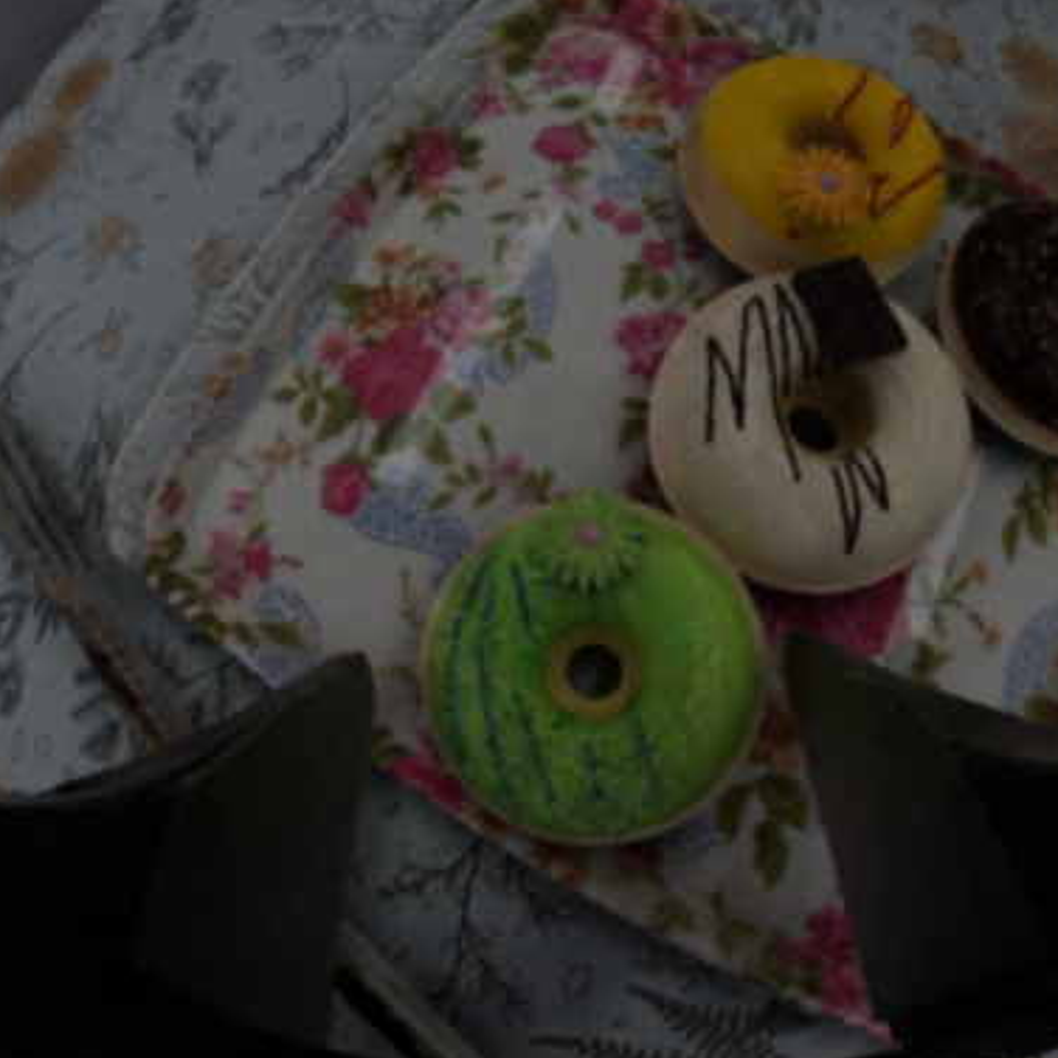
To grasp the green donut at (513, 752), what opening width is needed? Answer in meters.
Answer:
Looks like 0.067 meters.
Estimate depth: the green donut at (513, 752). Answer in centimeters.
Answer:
Maybe 13.9 centimeters.
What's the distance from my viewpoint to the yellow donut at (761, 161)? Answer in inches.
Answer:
Close to 6.2 inches.
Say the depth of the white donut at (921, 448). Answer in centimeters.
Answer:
Estimated at 14.5 centimeters.
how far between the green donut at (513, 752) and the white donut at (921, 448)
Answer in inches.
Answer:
approx 3.9 inches
